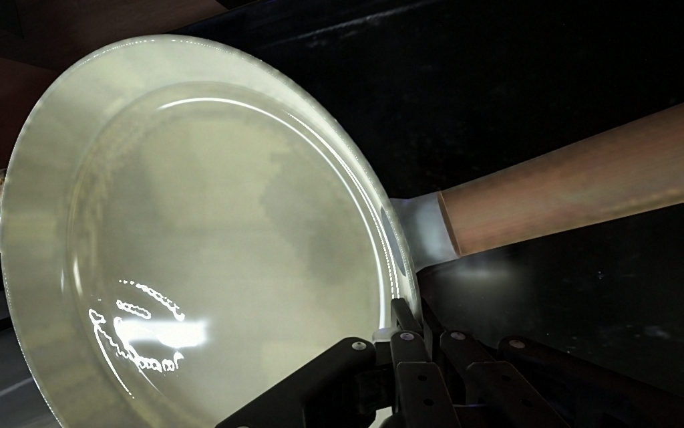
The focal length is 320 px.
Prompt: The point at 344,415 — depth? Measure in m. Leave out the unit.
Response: 0.109

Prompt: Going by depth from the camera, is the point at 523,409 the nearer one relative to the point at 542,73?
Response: yes

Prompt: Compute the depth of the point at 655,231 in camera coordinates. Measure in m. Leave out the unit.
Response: 0.168

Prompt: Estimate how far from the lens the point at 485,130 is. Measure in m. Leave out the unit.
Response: 0.186

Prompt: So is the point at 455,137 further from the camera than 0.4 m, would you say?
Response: no

